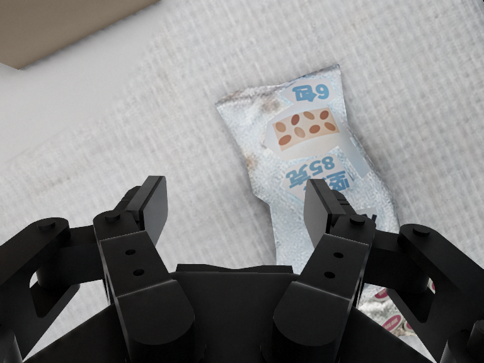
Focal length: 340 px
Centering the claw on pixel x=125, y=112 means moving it 3.9 inches to the left and 0.4 inches up.
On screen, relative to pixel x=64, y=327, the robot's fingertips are higher.
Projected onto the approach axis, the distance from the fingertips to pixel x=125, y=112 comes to 6.2 inches.
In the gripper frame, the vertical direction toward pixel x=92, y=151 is down.
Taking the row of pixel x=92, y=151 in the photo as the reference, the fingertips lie below it.
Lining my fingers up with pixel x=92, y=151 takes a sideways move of 5.1 inches to the left.
